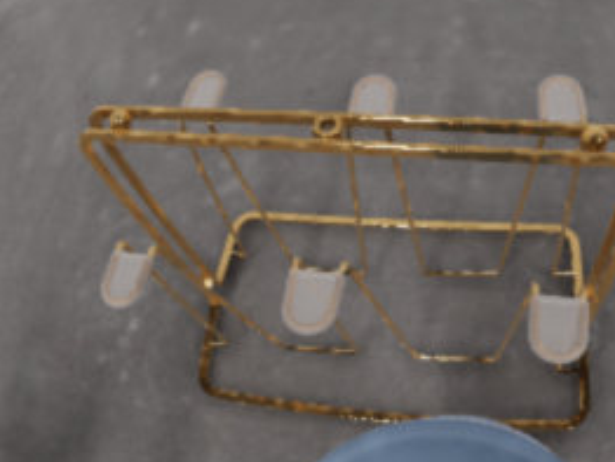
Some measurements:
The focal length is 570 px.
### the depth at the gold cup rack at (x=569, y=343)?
roughly 165 millimeters

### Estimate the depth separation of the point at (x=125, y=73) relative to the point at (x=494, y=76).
roughly 108 millimeters

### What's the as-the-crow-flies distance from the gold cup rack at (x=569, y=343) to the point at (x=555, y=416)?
roughly 146 millimeters

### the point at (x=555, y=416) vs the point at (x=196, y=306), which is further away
the point at (x=196, y=306)

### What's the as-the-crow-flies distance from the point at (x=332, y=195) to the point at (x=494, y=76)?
roughly 157 millimeters

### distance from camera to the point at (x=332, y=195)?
roughly 389 millimeters

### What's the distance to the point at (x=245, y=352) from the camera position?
roughly 352 millimeters

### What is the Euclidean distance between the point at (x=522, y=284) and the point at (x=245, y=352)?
roughly 176 millimeters

